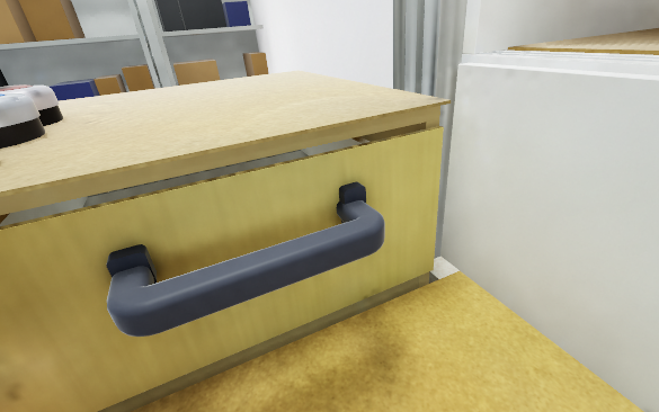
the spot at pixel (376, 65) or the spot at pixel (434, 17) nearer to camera the spot at pixel (434, 17)
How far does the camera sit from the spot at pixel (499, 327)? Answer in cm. 32.7 cm
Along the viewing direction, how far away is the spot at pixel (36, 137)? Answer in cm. 29.3 cm
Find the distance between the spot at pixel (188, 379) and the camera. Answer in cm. 31.3 cm
